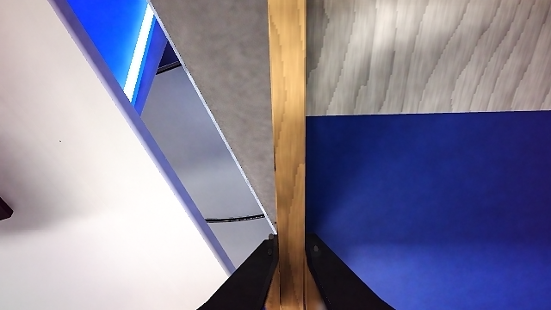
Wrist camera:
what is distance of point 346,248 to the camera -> Roughly 0.144 meters.
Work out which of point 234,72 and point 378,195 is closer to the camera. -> Point 378,195.
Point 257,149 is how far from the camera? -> Roughly 0.375 meters.
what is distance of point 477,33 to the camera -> Roughly 0.106 meters.
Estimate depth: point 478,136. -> Roughly 0.122 meters.
